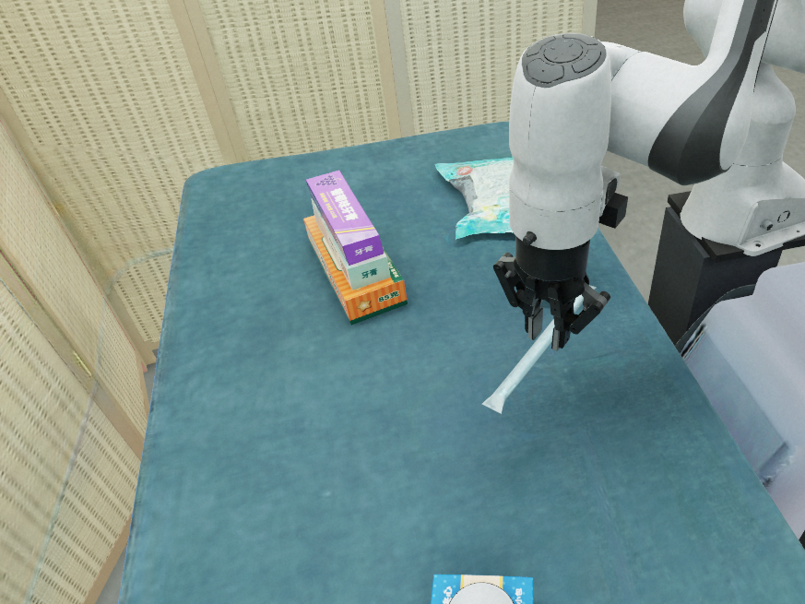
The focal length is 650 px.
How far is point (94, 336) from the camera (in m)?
1.54
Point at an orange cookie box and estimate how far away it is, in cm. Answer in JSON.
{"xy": [384, 290], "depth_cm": 93.8}
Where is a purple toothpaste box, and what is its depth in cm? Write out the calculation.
Location: (335, 212)
Endpoints: (327, 226), (362, 207)
Span in the image = √((362 − 327)² + (226 − 207)²) = 40 px
Physical span ≈ 5.8 cm
Depth = focal length × physical span ÷ span in the image = 650 × 5.8 ÷ 40 = 94.2 cm
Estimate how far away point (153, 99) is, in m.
1.54
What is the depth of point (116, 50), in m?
1.47
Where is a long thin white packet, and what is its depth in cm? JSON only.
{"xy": [538, 345], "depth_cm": 74.3}
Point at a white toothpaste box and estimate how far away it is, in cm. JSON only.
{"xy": [379, 266], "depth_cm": 92.5}
